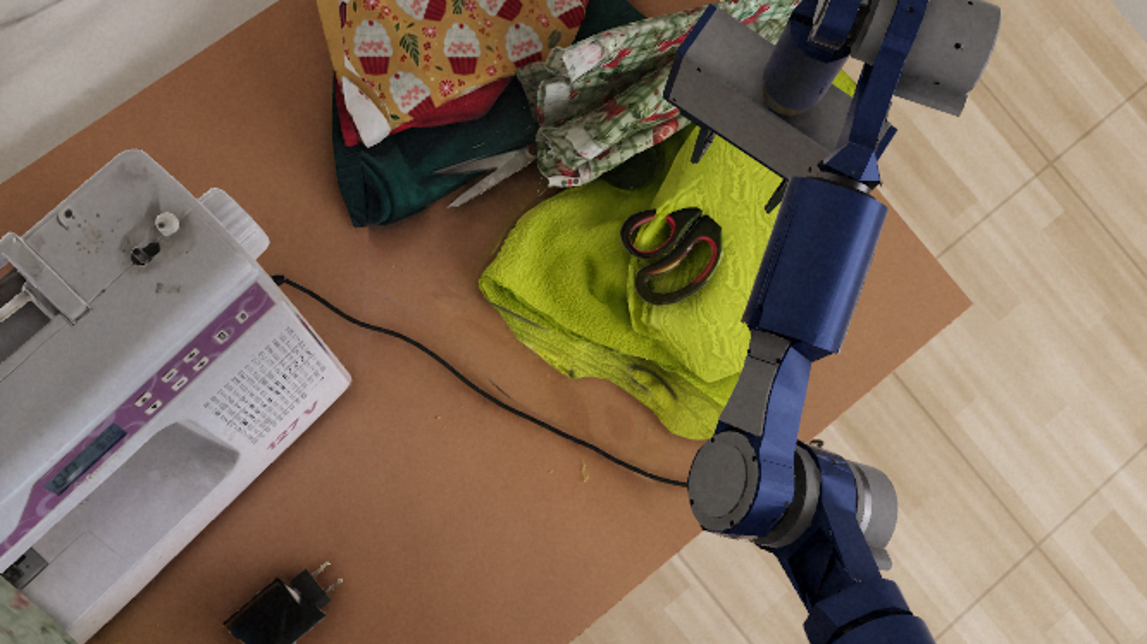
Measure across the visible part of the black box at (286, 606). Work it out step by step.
Real size ~ 5.0 cm
Edge pixels: (268, 585), (308, 631)
Size in the image = sqrt((308 - 268)**2 + (631 - 585)**2) = 61 px
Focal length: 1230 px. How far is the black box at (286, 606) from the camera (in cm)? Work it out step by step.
Distance from the camera = focal length * real size / size in the image = 1230 * 5.0 / 61 = 100.8 cm
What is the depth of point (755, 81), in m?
0.827
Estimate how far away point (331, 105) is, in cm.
110.8
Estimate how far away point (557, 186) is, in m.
1.125
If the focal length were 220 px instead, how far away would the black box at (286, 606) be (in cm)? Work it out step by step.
Distance from the camera = focal length * real size / size in the image = 220 * 5.0 / 61 = 18.0 cm
